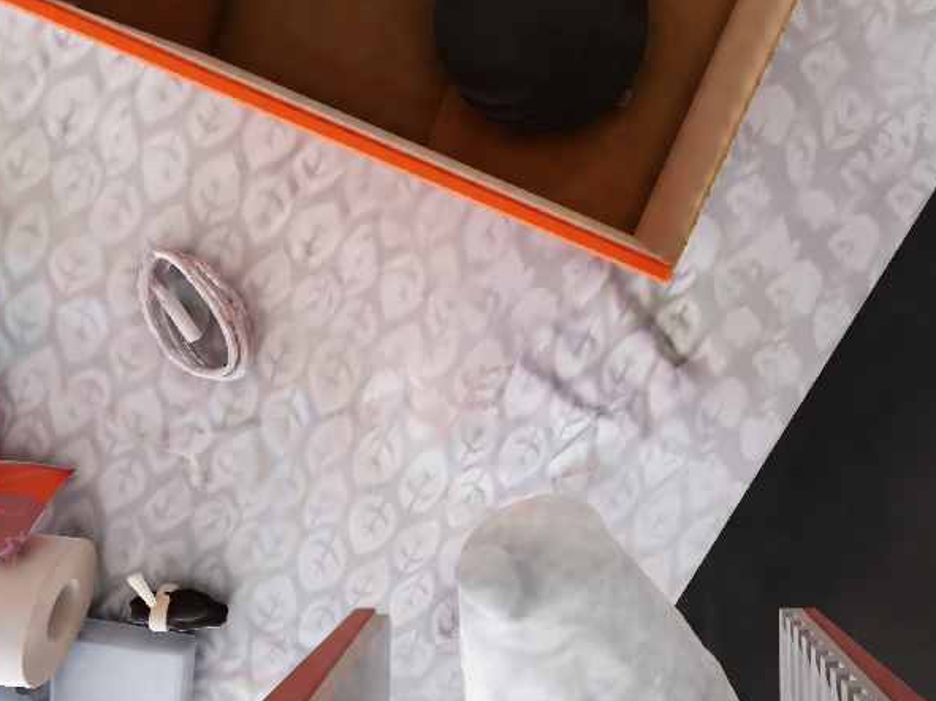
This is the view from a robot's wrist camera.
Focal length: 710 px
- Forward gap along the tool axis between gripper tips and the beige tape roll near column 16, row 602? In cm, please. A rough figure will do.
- About 15 centimetres
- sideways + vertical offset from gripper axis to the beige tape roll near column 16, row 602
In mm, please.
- Left: 213 millimetres, then down: 39 millimetres
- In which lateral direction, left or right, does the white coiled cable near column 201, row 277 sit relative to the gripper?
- Left
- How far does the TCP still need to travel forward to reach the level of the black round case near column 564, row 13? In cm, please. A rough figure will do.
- About 11 centimetres
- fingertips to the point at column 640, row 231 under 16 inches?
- Yes
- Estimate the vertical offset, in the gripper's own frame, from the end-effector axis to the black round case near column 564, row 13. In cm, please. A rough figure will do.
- Up: 17 centimetres
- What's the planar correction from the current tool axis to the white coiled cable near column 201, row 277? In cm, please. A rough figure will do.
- Left: 15 centimetres, then up: 9 centimetres
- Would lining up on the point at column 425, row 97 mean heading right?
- No
